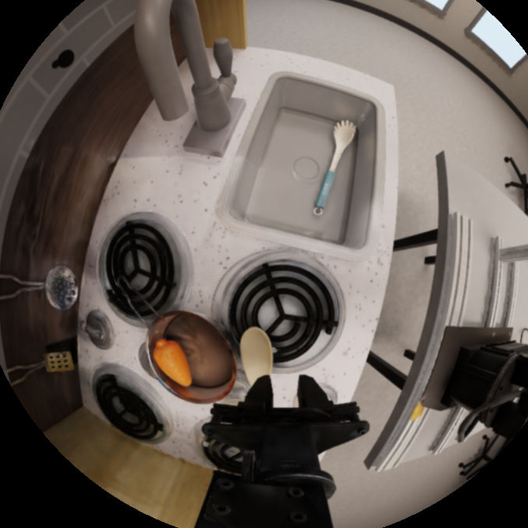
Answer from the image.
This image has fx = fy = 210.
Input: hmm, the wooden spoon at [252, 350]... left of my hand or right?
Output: For the wooden spoon at [252, 350], it's left.
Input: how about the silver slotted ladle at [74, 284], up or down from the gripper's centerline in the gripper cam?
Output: Up from the camera's view.
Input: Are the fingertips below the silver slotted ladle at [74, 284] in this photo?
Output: Yes.
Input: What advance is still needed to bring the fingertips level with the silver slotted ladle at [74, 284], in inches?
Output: Roughly 0.4 in ahead of the tips.
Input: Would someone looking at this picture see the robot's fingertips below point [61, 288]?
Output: Yes.
